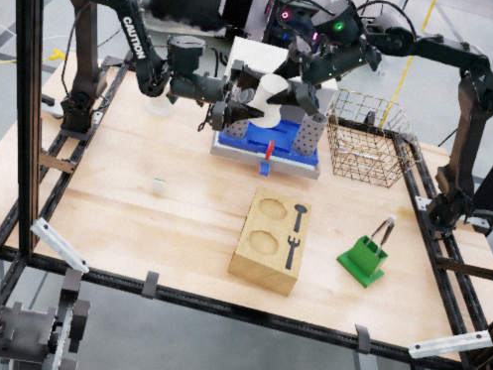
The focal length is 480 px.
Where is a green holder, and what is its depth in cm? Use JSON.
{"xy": [365, 259], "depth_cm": 102.1}
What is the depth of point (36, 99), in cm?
70.0
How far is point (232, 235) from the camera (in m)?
1.05
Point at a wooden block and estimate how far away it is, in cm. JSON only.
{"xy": [267, 239], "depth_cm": 98.9}
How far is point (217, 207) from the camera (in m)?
1.11
